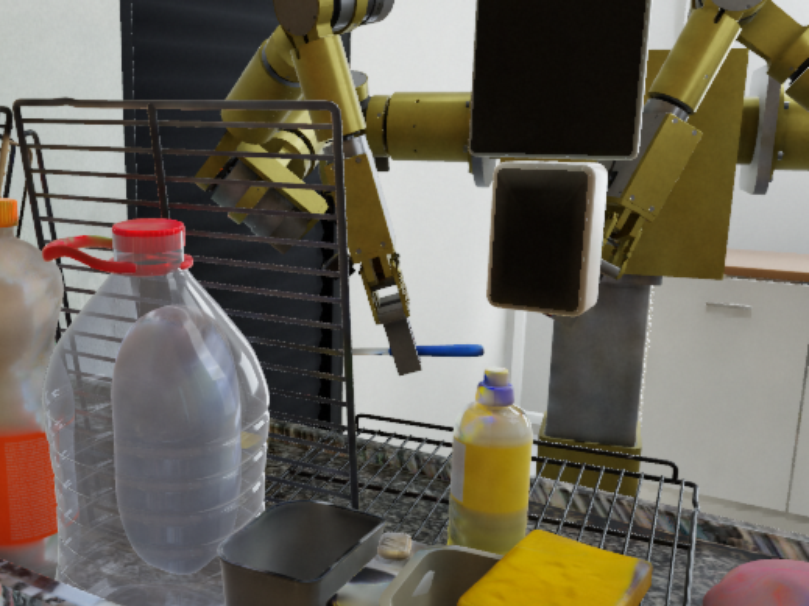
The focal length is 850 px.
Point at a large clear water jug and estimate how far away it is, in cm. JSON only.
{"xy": [123, 421], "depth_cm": 56.0}
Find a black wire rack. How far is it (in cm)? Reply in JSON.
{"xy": [167, 103], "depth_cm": 60.9}
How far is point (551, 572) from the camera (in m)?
0.50
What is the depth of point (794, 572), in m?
0.67
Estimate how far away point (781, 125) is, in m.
1.07
